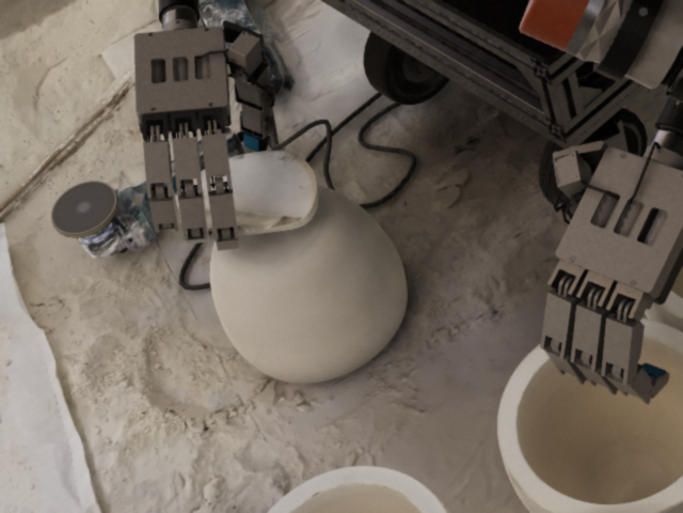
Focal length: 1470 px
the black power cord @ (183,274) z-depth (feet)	6.3
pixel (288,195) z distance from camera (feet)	5.5
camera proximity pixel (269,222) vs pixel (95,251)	pixel (269,222)
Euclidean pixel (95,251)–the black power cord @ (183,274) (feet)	0.4
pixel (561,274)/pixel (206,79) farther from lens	pixel (206,79)
